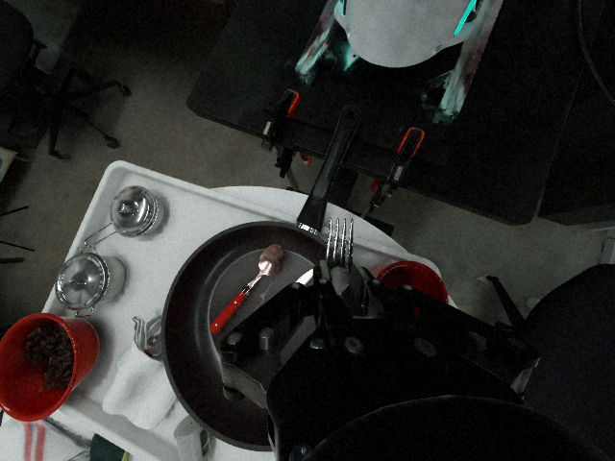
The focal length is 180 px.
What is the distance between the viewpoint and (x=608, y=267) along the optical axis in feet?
1.689

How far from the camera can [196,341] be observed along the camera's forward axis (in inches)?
12.20

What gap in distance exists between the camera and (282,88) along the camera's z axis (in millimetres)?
312

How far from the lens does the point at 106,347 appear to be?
0.343 metres

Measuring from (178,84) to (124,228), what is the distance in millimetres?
1571

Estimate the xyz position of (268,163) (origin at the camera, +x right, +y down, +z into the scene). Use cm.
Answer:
(-25.0, -42.8, 115.9)

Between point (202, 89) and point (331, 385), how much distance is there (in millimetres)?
464

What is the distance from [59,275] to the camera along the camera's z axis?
0.329 m

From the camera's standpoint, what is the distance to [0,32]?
0.837 metres

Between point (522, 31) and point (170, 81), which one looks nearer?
point (522, 31)

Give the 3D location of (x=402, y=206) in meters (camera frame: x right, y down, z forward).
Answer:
(0.542, -0.135, 1.035)

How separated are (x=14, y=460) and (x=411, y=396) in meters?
0.662

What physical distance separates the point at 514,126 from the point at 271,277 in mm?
447

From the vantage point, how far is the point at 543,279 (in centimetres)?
91.4

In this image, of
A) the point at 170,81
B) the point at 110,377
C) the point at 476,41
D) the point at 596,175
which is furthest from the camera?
the point at 170,81

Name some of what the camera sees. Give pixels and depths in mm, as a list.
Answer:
- white towel [146, 376]: 291 mm
- red bowl [13, 361]: 316 mm
- chair [18, 56]: 876 mm

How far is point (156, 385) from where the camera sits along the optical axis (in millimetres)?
306

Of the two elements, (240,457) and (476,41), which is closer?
(476,41)
